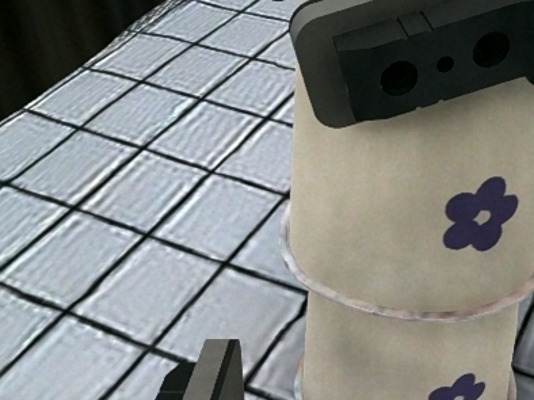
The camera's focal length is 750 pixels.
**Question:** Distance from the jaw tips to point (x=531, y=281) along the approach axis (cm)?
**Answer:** 2.1 cm

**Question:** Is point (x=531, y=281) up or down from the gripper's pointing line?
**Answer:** Up

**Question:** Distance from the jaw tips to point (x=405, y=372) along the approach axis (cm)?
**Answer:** 2.3 cm

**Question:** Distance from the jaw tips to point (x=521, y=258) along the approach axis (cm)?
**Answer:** 1.7 cm

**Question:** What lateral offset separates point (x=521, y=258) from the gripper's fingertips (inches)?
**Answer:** Right by 0.8 in

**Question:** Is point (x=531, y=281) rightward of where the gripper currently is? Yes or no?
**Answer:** Yes

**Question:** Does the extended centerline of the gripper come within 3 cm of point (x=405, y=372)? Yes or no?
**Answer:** Yes

